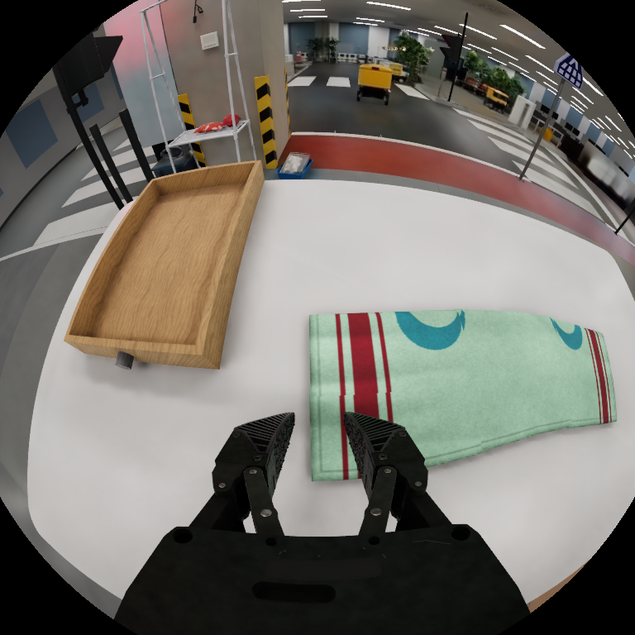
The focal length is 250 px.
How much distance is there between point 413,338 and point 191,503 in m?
0.248

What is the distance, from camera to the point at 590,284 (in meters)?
0.268

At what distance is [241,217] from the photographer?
25.8 centimetres

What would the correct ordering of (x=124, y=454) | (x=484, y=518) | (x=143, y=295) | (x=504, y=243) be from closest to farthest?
1. (x=484, y=518)
2. (x=124, y=454)
3. (x=143, y=295)
4. (x=504, y=243)

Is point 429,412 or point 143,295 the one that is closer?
point 429,412

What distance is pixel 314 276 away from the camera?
0.260 meters

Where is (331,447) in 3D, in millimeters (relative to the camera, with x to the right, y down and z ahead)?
(10, 99, 174)

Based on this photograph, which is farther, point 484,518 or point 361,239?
point 361,239

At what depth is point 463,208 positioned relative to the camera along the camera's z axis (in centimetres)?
32.8

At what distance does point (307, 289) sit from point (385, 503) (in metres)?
0.208

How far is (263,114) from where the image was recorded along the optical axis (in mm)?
1366

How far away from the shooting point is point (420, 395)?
7.55 inches

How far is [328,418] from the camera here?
0.607 feet

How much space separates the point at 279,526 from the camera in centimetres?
6.0

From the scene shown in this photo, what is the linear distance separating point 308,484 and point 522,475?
0.213 meters

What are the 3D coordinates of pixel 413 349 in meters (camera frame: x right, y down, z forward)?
(0.086, 0.028, 0.212)

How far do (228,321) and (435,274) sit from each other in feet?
0.754
